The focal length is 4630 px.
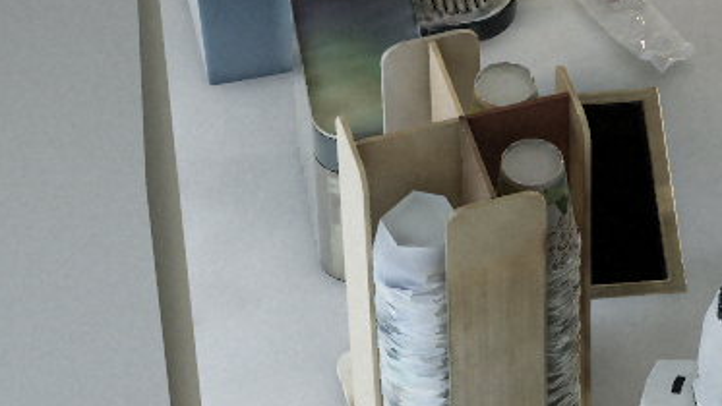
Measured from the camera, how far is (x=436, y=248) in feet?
13.961

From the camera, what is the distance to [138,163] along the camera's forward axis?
256.7cm

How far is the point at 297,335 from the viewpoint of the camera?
15.474 ft

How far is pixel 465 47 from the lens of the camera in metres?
4.364

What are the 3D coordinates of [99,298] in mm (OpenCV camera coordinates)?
(-149, 55, 2650)

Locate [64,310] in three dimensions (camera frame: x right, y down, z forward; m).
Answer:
(-0.170, 0.062, 2.656)

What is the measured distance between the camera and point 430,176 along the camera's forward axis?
4.320 metres

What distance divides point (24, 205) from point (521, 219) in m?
1.678

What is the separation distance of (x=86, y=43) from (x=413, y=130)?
178.5 centimetres

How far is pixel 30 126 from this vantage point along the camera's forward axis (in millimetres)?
2539

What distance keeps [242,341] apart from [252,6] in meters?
0.383

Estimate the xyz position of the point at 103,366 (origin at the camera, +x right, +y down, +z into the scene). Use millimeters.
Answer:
(-150, 95, 2695)

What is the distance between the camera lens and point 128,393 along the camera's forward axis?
2.715 meters

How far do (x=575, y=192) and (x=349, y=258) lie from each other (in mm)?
228

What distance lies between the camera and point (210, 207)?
4837 millimetres

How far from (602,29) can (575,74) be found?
0.235 ft

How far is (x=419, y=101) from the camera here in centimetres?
440.1
